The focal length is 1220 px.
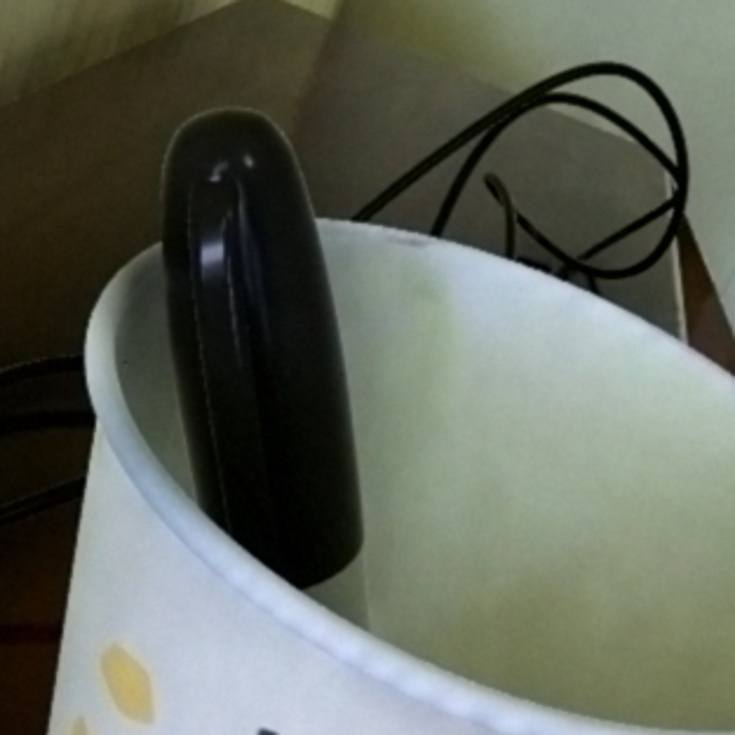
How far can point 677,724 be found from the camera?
16.2cm

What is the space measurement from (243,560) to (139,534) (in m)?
0.016

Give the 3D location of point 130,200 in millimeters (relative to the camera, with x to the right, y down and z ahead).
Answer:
(-80, -57, 413)

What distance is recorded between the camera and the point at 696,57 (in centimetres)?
111.4

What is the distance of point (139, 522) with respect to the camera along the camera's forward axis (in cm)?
10.9

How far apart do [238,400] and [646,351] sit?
0.225ft

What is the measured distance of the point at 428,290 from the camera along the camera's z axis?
0.170 m

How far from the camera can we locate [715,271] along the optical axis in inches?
47.31

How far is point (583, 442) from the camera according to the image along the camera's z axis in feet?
0.572

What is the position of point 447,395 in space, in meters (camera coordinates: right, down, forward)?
(0.012, 0.004, 0.177)

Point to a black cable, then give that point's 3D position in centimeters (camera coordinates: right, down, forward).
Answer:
[496,184], at (4.6, -6.4, 42.4)

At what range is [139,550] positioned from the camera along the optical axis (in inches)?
4.31

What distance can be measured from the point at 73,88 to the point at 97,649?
400 millimetres

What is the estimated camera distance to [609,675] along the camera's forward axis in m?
0.174
